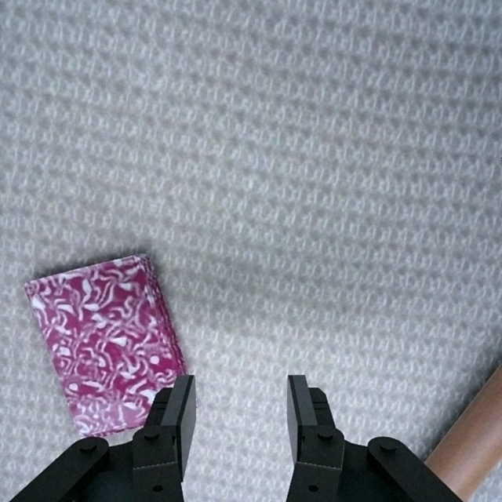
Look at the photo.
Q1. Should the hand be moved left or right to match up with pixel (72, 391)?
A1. Left

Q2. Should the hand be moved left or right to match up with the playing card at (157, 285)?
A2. Left

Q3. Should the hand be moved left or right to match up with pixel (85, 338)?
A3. Left

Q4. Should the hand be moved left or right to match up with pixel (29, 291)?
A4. Left

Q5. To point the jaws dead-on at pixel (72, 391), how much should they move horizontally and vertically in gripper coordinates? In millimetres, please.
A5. Left 85 mm, then down 24 mm

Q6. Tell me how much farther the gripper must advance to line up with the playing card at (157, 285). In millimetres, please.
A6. Roughly 55 mm

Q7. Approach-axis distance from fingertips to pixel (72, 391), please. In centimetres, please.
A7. Roughly 4.9 cm

